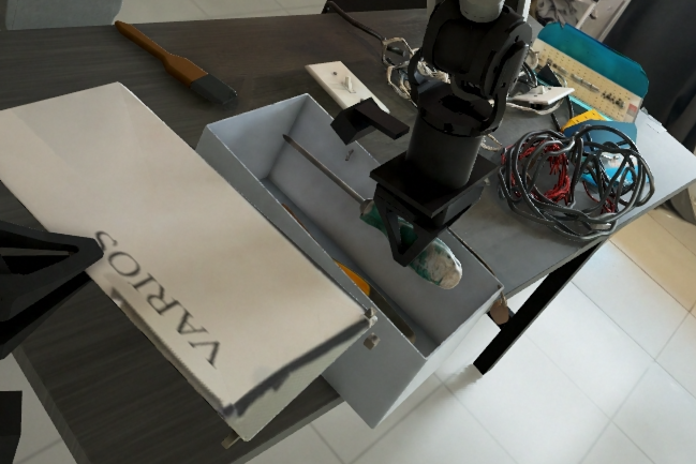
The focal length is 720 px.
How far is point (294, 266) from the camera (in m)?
0.526
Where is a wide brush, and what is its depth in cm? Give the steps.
Location: (200, 85)
Opposite edges: (118, 29), (231, 100)
Size in the image = √((231 − 118)² + (100 − 29)²) = 133 px
True size ≈ 16.9 cm
Distance = focal length × true size / size in the image = 720 × 16.9 / 133 = 91.5 cm
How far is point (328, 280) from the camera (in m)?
0.530
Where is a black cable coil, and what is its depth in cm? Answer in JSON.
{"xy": [589, 218], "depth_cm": 102.9}
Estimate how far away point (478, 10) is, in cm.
50.0
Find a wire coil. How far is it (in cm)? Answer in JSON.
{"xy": [564, 166], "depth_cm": 107.0}
